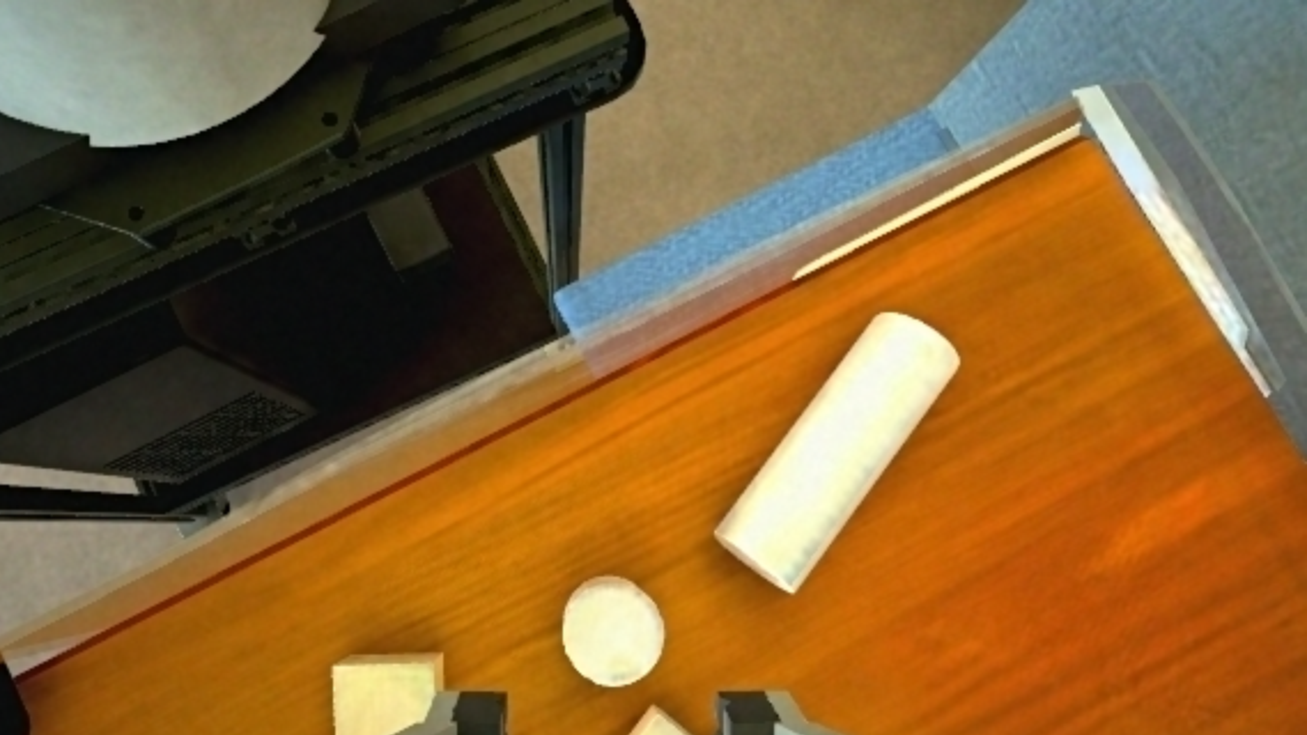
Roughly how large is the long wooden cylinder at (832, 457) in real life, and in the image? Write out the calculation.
Real size ~ 9.0 cm
Edge pixels: (750, 567), (930, 327)
Size in pixels = sqrt((930 - 750)**2 + (567 - 327)**2) = 300 px
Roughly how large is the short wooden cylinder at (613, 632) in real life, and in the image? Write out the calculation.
Real size ~ 3.0 cm
Edge pixels: (613, 577), (613, 686)
Size in pixels = 686 - 577 = 109 px
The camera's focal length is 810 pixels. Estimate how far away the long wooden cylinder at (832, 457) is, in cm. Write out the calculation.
Depth = focal length * real size / size in pixels = 810 * 9.0 / 300 = 24.3 cm
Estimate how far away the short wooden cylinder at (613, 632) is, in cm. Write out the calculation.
Depth = focal length * real size / size in pixels = 810 * 3.0 / 109 = 22.3 cm
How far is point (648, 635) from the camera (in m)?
0.231
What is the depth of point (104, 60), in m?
0.216
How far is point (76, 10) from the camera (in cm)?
20.0
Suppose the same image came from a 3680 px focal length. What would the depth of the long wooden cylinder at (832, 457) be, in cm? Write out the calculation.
Depth = focal length * real size / size in pixels = 3680 * 9.0 / 300 = 110.4 cm
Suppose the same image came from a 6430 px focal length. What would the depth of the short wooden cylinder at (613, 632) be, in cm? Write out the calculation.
Depth = focal length * real size / size in pixels = 6430 * 3.0 / 109 = 177.0 cm
